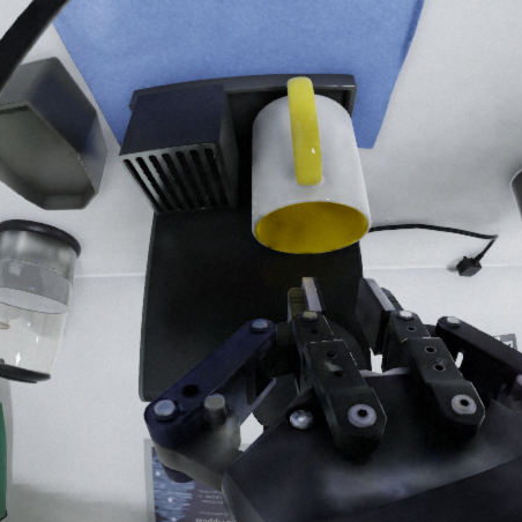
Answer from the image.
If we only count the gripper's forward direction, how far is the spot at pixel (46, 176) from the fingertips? 0.129 meters
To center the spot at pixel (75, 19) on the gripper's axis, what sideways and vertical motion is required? 0.166 meters to the left / 0.175 meters up
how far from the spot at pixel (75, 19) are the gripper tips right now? 0.248 meters
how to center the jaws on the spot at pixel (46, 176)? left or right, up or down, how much 0.249 meters to the left / 0.060 meters up
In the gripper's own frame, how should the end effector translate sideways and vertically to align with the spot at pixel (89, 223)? 0.304 meters to the left / 0.027 meters down
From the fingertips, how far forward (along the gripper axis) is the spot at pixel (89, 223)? 0.291 meters
